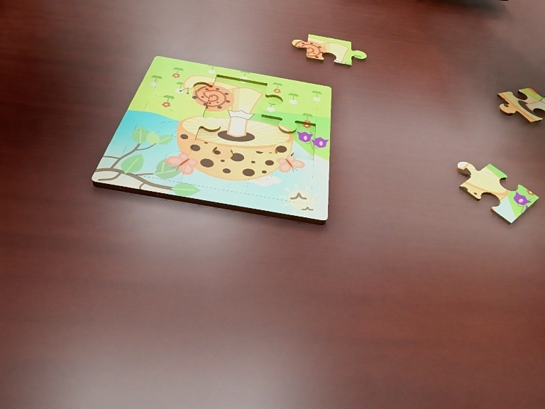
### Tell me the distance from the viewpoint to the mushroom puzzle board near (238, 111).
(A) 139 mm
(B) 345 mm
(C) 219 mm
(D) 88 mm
B

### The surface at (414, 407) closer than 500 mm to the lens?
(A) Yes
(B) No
A

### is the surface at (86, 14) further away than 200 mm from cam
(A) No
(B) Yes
B

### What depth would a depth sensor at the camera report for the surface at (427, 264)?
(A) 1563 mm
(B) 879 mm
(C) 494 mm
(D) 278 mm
D

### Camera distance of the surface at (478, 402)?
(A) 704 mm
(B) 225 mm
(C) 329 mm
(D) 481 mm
B

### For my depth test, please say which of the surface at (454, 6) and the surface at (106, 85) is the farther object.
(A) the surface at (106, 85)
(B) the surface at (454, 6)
B

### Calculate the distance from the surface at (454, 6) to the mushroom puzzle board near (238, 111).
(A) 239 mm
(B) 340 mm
B

